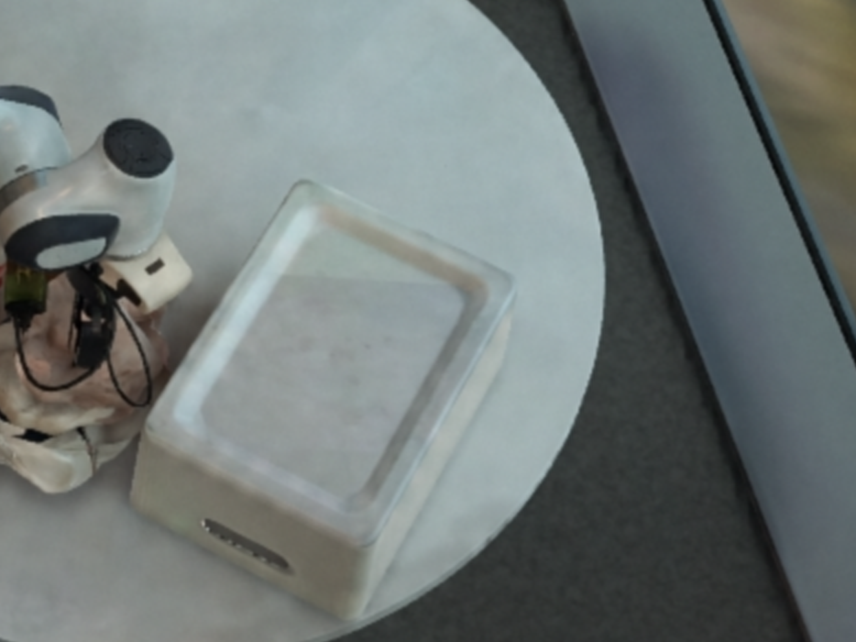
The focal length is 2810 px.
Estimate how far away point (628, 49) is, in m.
4.171
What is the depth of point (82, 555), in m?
2.916
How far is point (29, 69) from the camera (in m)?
3.250
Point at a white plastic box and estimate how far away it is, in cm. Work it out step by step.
Position in the image: (392, 383)
Edges: (228, 560), (415, 227)
Size in pixels = sqrt((415 - 228)^2 + (560 - 227)^2) = 382 px
Real size: about 39.9 cm
Depth = focal length * real size / size in pixels = 2810 * 39.9 / 382 = 293.5 cm
